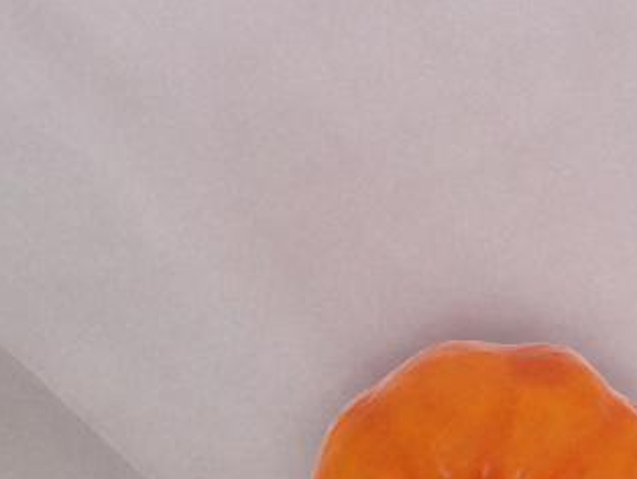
Between point [548, 84] and point [125, 408], what's closest to the camera?
Answer: point [548, 84]
Between point [540, 15] and point [505, 388], what's closest to the camera?
Answer: point [505, 388]
How much distance separates the camera from point [454, 47]?
Answer: 0.173 metres
Estimate how far from the lens point [218, 231] is.
Answer: 0.194 metres
How far is point [178, 60] from where the picture was taken?
Answer: 0.188 metres
How far is point [454, 47] away from point [540, 15]?
Answer: 0.020 metres
